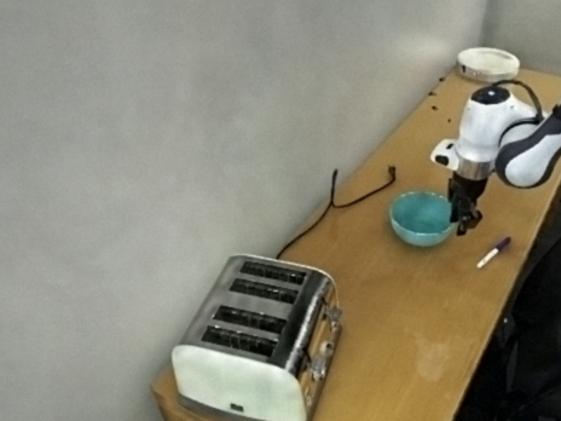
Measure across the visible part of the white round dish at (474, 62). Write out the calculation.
Real size: about 24.1 cm
Edges: (457, 60), (518, 60)
Apparent size = 518 - 457 = 61 px
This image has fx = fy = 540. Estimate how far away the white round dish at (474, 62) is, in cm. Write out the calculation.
Depth = focal length * real size / apparent size = 540 * 24.1 / 61 = 213.3 cm
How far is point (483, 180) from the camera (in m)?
1.119
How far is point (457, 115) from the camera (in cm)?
186.3
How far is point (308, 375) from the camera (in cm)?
95.7
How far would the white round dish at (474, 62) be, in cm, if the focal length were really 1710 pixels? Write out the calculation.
Depth = focal length * real size / apparent size = 1710 * 24.1 / 61 = 675.6 cm
